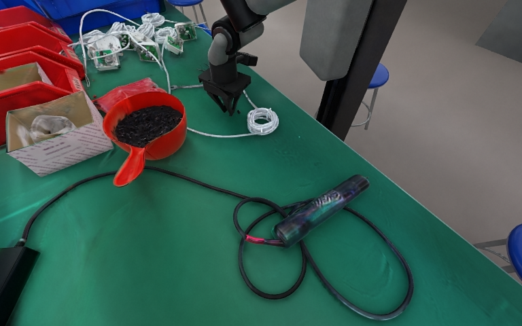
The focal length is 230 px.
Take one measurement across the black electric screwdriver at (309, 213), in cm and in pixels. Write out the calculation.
Actual span ≈ 5.3 cm
Edge pixels: (302, 201), (317, 226)
Span in pixels = √((317 − 302)² + (226 − 201)²) = 29 px
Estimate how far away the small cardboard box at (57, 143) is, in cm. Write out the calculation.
Actual span ≈ 15.1 cm
Edge pixels: (43, 103), (66, 167)
Span in pixels = √((66 − 43)² + (167 − 103)²) = 68 px
Depth = focal length × actual span / span in pixels = 230 × 15.1 / 68 = 51.1 cm
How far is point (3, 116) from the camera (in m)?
0.491
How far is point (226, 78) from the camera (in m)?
0.476
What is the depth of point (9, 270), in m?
0.335
